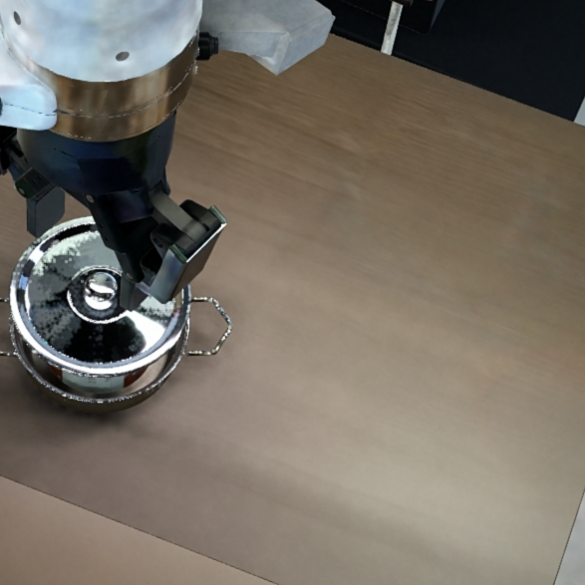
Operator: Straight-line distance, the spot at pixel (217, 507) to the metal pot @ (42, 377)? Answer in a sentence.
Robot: A string stretched from the spot at pixel (217, 507) to the metal pot @ (42, 377) would measure 12.4 centimetres.
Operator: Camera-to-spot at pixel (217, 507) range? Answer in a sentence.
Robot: Relative to the camera, the spot at pixel (217, 507) sits at a depth of 111.5 centimetres.
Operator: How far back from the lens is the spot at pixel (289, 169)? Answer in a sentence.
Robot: The camera depth at the spot at pixel (289, 169) is 122.2 centimetres.
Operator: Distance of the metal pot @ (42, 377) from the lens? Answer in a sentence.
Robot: The distance between the lens and the metal pot @ (42, 377) is 114.1 centimetres.
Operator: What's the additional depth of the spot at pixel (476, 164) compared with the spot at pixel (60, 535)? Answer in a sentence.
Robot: In this image, the spot at pixel (476, 164) is behind the spot at pixel (60, 535) by roughly 27.2 centimetres.
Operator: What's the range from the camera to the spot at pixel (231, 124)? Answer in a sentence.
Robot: From the viewpoint of this photo, the spot at pixel (231, 124) is 123.3 centimetres away.
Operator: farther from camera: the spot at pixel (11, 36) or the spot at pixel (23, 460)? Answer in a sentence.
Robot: When the spot at pixel (11, 36) and the spot at pixel (23, 460) are compared by camera distance, the farther is the spot at pixel (23, 460).
